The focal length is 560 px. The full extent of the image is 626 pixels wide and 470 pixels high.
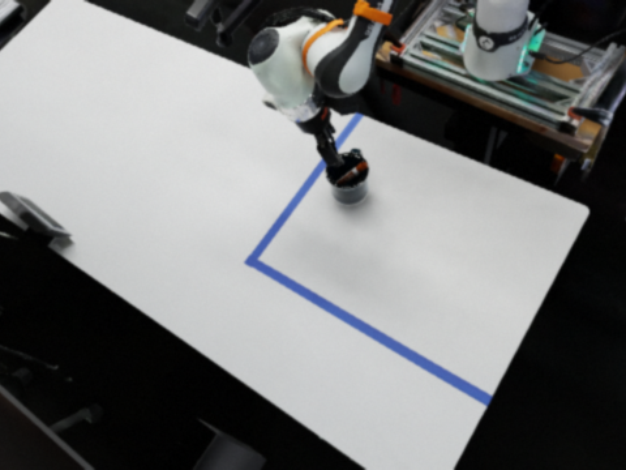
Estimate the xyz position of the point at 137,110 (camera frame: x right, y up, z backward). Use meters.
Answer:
(-0.528, 0.375, -1.677)

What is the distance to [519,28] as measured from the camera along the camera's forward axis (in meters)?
1.305

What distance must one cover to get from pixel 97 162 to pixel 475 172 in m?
1.044

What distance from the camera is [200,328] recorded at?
1.329m

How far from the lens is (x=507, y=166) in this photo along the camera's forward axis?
6.967ft

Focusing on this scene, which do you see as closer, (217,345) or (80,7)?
(217,345)

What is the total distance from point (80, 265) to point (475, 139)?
114.9cm

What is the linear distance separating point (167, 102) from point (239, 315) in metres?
0.728

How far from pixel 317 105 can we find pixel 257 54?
0.164 metres

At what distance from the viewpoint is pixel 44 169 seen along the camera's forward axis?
1626mm

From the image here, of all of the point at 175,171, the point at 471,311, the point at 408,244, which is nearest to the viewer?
the point at 471,311

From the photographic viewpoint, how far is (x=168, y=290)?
1387mm

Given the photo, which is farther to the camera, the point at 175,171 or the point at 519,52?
the point at 175,171

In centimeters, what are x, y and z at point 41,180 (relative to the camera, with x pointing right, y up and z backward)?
(-79.2, 15.8, -160.8)

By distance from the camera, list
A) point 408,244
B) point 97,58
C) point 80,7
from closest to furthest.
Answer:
point 408,244
point 97,58
point 80,7

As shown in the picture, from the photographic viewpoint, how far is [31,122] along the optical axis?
1.721 m

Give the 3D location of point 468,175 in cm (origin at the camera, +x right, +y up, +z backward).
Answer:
(38.3, 14.6, -141.3)

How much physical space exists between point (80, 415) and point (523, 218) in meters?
1.606

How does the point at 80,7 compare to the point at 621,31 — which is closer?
the point at 621,31

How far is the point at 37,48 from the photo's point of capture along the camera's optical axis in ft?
6.149

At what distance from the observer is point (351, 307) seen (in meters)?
1.301

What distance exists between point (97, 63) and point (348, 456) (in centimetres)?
142.1

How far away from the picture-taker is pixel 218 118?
63.63 inches
